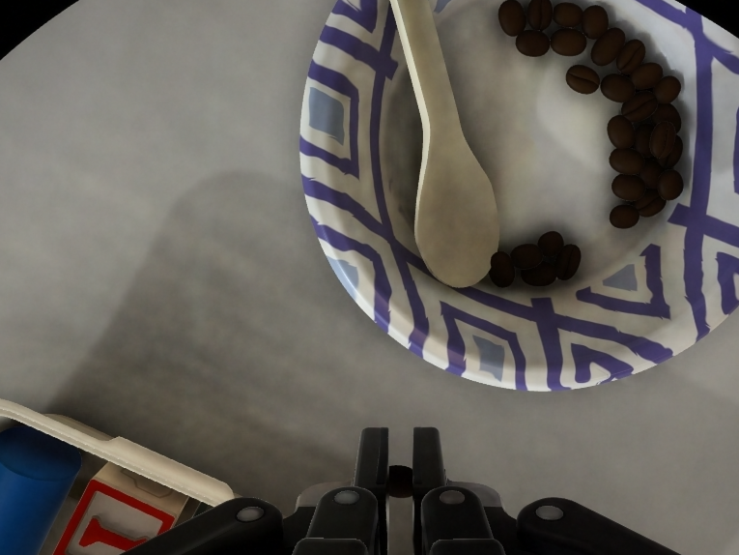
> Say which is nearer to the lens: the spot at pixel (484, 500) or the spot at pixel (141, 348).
The spot at pixel (484, 500).
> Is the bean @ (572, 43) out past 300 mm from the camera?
No
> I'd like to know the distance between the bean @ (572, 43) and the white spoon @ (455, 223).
Roughly 69 mm in a straight line.
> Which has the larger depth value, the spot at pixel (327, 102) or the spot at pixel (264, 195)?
The spot at pixel (264, 195) is further.
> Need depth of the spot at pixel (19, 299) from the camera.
Its depth is about 258 mm.
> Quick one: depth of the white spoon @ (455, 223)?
The depth is 240 mm.
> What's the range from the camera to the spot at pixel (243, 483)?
Maybe 269 mm.
